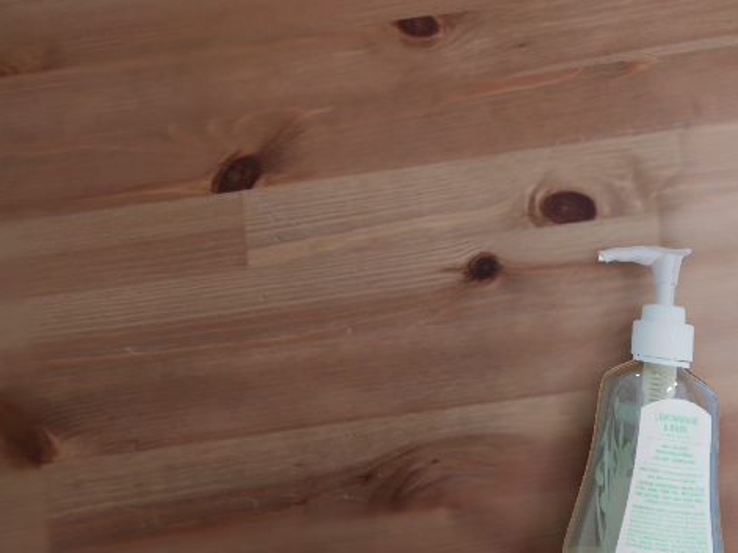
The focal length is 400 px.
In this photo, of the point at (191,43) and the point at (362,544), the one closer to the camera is the point at (362,544).
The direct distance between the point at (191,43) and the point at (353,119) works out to 11 centimeters.
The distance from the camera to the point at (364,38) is 25 centimeters.
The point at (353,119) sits 24 centimeters from the camera.
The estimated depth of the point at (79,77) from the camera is 29 centimeters.
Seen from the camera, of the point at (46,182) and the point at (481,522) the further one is the point at (46,182).
